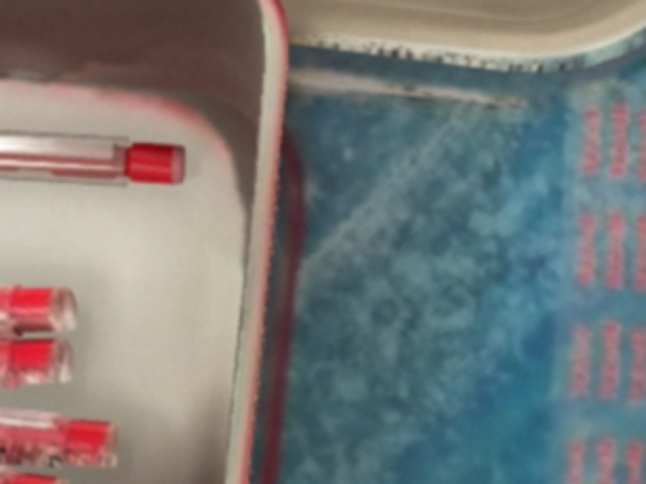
Q1. i need the depth for the surface at 264,287
(in centimetres) Number only.
A1. 18.7

Q2. Less than 20 cm between the lens and the surface at 110,217?
A2. no

Q3. please estimate depth for the surface at 339,38
(in centimetres) Number only.
A3. 24.6

Q4. Find out if the surface at 146,356 is farther than 38 cm from the camera
A4. no

Q5. Range to the surface at 508,66 in centimetres? Number only.
A5. 24.7

